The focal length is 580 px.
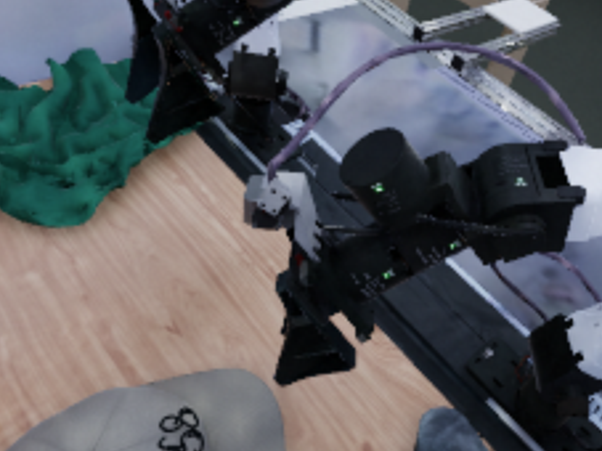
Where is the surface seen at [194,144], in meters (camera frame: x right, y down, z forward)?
(-0.161, -0.129, 0.932)

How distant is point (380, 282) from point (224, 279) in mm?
351

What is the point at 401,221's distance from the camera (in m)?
0.418

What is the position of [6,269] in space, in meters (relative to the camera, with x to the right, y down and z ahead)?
(-0.340, 0.048, 0.749)

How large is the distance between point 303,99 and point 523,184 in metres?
0.693

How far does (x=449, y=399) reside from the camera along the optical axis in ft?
2.326

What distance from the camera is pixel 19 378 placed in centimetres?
66.6

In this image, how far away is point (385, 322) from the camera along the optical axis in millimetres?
772

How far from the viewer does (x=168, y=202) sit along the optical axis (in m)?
0.847

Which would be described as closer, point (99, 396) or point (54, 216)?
point (99, 396)

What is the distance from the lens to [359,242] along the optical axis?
464 millimetres

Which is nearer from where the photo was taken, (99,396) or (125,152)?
(99,396)

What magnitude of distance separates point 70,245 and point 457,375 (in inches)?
20.26

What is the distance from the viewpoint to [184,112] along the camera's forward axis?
0.601 meters

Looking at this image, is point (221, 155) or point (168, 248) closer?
point (168, 248)

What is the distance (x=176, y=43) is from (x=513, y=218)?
337mm

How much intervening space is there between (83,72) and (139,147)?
220 mm

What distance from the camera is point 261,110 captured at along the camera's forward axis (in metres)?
0.914

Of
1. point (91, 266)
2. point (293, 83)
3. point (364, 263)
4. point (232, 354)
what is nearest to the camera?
point (364, 263)

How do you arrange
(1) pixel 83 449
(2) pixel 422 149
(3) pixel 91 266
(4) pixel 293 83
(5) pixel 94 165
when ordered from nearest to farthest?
(1) pixel 83 449, (3) pixel 91 266, (5) pixel 94 165, (2) pixel 422 149, (4) pixel 293 83

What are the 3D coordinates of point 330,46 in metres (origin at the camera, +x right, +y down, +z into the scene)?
(0.062, -0.372, 1.173)

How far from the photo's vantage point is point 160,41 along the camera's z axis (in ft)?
1.729

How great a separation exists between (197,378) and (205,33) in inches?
14.53
